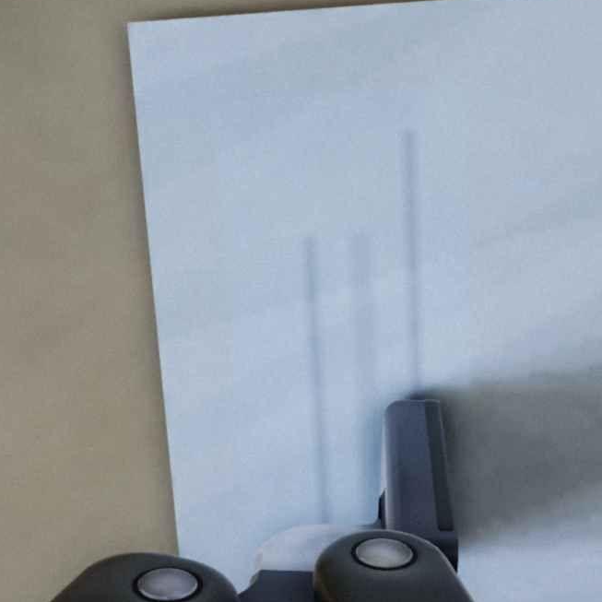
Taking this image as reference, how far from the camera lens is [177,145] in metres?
0.16

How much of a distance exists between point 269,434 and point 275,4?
0.163ft

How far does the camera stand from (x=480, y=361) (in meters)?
0.16

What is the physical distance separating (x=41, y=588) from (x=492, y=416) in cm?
6.1

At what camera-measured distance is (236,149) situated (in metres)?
0.16

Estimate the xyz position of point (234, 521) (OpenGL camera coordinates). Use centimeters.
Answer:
(-0.8, -2.7, -17.0)

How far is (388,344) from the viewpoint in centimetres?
16.2

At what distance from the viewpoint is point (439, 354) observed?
0.533 ft

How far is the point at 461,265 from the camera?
6.26 inches

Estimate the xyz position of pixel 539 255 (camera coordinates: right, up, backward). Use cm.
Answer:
(2.7, 0.5, -15.8)

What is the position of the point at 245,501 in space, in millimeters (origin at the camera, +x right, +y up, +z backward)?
(-7, -24, -169)

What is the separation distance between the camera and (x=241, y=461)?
16.8cm

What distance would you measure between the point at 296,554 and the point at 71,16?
0.210ft

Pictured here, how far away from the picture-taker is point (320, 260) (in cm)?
15.9

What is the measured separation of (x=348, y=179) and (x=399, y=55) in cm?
1.5

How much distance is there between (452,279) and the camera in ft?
0.52
